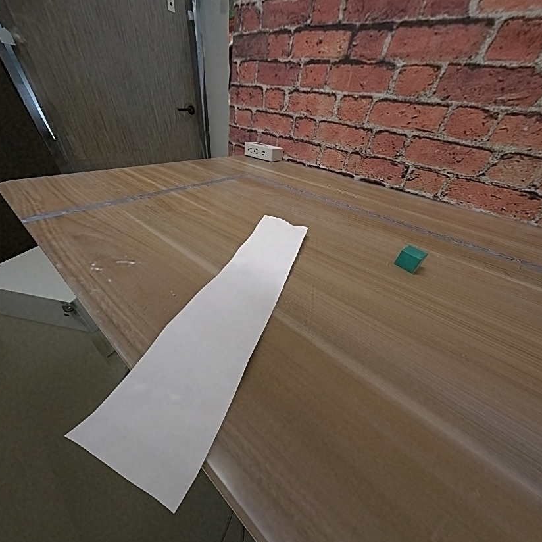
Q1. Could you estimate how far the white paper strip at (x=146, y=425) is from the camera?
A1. 131 mm.

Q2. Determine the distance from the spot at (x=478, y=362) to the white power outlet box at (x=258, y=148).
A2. 816 mm.

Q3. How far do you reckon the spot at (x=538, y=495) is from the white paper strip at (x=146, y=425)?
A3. 237 mm.

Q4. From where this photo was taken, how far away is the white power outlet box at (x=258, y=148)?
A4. 733 mm.

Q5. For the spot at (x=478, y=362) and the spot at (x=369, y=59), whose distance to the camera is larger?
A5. The spot at (x=369, y=59).

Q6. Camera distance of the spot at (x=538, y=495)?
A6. 122 mm.

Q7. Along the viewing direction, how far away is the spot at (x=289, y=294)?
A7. 226 mm.

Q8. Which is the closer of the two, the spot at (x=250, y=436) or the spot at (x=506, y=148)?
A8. The spot at (x=250, y=436).

